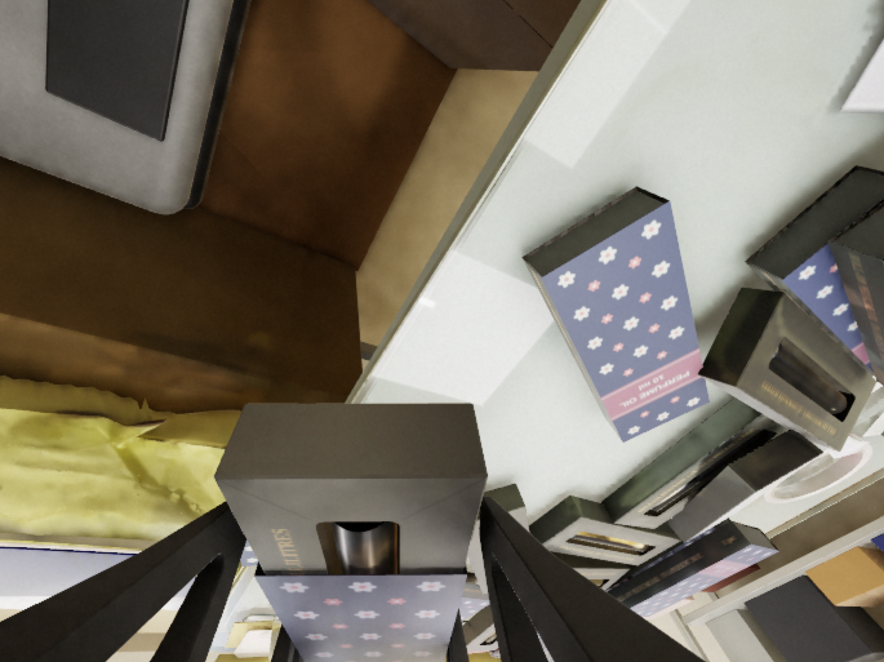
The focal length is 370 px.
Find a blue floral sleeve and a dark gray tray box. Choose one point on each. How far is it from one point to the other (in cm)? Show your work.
Blue floral sleeve: at (345, 641), depth: about 14.1 cm
Dark gray tray box: at (276, 458), depth: about 8.1 cm
Difference across the image: about 9.4 cm
Depth difference = 14.1 - 8.1 = 6.0 cm
Distance = sqrt(difference across the image^2 + depth difference^2) = sqrt(9.4^2 + 6.0^2) = 11.2 cm
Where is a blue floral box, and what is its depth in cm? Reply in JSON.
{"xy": [652, 342], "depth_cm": 20.3}
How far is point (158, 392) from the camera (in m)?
0.525
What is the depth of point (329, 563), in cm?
11.4
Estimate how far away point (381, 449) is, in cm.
8.3
